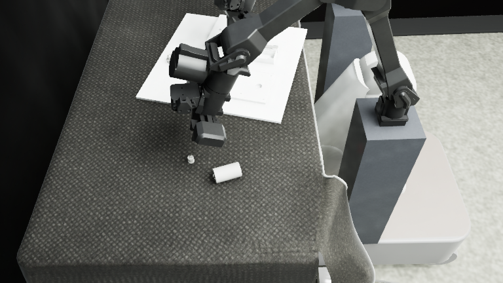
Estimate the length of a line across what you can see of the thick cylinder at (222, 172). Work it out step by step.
Actual size ≈ 6.3 cm
Edge pixels: (212, 176), (240, 168)
Size in pixels = √((240 - 212)² + (176 - 168)²) = 29 px
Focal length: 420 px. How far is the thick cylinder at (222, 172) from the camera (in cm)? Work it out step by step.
Distance = focal length × actual size / size in pixels = 420 × 6.3 / 29 = 91.2 cm
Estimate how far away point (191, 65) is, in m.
0.766
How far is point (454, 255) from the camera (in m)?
1.546
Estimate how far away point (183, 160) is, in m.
0.963
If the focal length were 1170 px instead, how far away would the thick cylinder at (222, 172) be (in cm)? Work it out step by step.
Distance = focal length × actual size / size in pixels = 1170 × 6.3 / 29 = 254.2 cm
